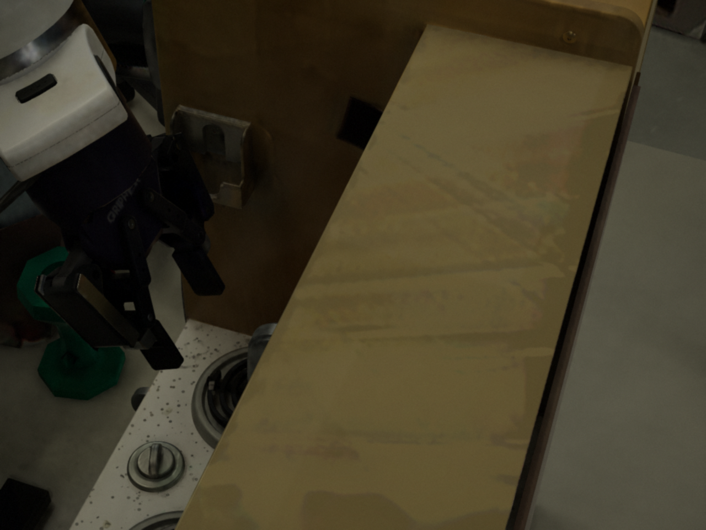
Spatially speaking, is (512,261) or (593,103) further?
(593,103)

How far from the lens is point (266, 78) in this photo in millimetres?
965

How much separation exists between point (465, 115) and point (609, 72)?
118 millimetres

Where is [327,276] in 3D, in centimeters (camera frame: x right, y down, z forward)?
(-1.5, 0.7, 69.6)

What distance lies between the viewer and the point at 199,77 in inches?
38.86

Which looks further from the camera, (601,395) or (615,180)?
(601,395)

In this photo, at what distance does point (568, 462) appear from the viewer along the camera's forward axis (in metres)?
1.79

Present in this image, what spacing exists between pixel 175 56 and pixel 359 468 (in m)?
0.49

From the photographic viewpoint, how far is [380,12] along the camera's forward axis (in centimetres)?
88.4

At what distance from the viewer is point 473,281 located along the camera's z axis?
696mm

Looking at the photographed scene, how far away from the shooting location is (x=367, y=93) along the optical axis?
0.94m

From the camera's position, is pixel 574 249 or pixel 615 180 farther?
pixel 615 180

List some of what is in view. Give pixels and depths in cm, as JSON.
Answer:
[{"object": "hob knob", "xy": [156, 455], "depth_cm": 108.2}]

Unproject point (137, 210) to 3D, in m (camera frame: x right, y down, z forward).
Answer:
(-0.126, -0.032, 0.689)

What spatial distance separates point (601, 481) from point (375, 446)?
1236 mm

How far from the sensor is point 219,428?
1.12 metres

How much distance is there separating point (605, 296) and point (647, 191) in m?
0.29

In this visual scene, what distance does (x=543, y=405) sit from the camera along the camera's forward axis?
114.0 cm
